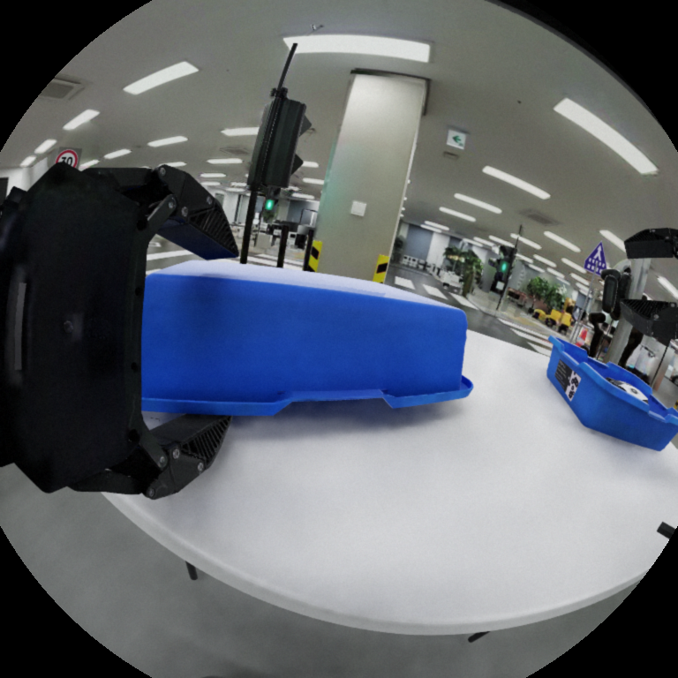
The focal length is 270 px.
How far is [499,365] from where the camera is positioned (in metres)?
0.419

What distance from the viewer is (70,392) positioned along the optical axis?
0.132 ft

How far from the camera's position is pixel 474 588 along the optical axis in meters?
0.085

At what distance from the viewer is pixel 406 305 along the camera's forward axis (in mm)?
199

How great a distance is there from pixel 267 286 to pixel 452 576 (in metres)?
0.203

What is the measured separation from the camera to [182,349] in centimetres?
14.0

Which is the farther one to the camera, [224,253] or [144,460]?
[224,253]

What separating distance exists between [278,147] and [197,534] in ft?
6.743

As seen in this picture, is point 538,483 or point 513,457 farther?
point 513,457

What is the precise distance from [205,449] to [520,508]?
221mm

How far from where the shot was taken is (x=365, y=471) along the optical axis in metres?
0.165

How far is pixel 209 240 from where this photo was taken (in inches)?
5.06

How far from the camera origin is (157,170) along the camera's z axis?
7.5 cm

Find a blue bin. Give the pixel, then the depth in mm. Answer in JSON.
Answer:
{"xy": [195, 345], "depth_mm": 143}

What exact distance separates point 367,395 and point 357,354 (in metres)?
0.030

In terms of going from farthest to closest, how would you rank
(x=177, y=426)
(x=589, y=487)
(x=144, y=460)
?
(x=589, y=487), (x=177, y=426), (x=144, y=460)

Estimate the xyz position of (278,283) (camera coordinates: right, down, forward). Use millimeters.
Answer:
(-38, -35, 163)

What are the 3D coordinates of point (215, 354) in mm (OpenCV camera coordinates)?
(-74, 9, 148)
